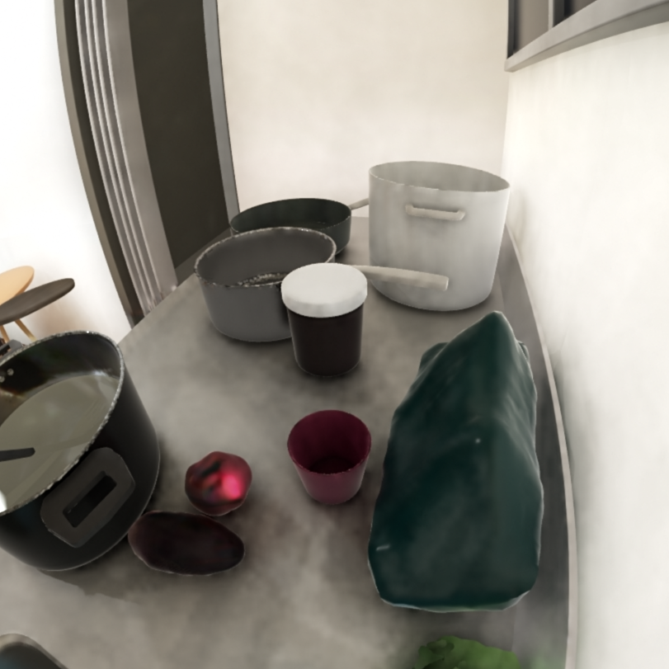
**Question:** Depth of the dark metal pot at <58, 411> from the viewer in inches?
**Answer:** ~14 inches

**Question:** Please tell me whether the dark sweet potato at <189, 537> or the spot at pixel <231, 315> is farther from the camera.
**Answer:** the spot at pixel <231, 315>

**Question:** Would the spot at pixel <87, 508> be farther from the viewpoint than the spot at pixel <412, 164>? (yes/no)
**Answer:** no

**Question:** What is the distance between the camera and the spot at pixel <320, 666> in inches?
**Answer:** ~8 inches

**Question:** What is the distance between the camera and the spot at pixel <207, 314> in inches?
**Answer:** ~23 inches

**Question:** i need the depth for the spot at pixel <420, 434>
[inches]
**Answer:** ~10 inches

